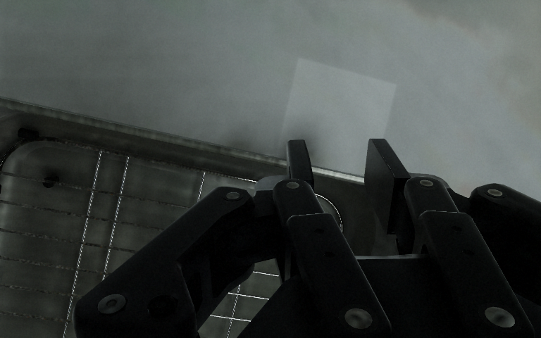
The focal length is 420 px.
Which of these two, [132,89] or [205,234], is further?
[132,89]

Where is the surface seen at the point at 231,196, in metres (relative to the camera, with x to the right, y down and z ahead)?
(-0.011, 0.008, 0.120)

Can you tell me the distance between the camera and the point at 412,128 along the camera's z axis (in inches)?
8.73

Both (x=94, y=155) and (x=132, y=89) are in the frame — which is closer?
(x=132, y=89)

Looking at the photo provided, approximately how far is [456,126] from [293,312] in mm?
177

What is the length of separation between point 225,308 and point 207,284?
382 mm

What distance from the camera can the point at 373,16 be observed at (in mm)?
211

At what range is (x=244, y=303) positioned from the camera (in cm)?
47.1

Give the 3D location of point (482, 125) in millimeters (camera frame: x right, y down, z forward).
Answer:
(115, -23, 228)

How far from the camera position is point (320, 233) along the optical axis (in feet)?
0.323

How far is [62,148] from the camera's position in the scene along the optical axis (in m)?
0.420

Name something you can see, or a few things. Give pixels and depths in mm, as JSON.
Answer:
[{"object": "sink rack", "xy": [34, 137], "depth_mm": 394}]

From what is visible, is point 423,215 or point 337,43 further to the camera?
point 337,43

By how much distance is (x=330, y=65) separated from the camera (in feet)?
0.689

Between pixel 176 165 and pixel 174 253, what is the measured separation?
332 mm

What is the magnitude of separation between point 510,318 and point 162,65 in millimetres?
171

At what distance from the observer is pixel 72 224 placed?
0.434 meters

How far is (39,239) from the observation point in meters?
0.430
